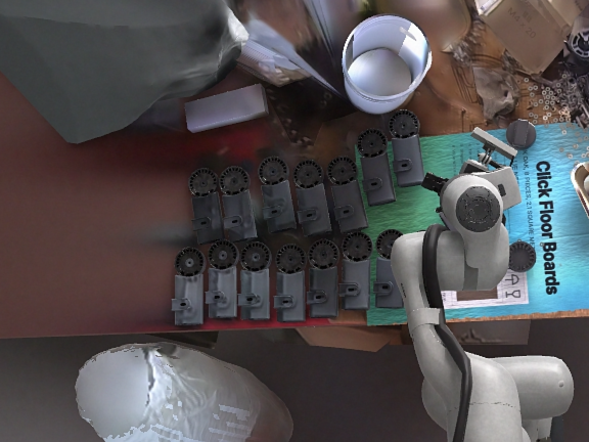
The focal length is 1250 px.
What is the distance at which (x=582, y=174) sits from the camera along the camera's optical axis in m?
2.491

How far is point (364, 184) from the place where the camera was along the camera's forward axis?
257.6 cm

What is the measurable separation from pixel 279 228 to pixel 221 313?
0.698ft

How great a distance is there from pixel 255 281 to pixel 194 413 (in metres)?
0.332

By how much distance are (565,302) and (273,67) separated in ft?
2.573

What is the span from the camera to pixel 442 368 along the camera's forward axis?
185.2 cm

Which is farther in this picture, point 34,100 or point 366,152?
point 34,100

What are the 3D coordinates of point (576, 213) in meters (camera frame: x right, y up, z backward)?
(0.567, 0.015, -2.508)

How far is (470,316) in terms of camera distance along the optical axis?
2513 mm

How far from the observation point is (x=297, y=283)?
2570mm

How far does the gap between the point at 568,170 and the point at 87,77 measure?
3.421 feet

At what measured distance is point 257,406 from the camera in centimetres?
289.6

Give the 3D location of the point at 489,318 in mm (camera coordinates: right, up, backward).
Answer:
(391, -196, -2504)

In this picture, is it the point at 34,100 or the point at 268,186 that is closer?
the point at 268,186

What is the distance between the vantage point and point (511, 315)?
2.496 m

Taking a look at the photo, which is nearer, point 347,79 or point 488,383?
point 488,383

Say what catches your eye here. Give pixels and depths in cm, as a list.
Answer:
- white plastic bucket [381, 77]: 264.8 cm
- housing [353, 211]: 256.7 cm
- flat grey box [255, 100]: 266.5 cm

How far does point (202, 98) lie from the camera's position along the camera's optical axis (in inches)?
105.98
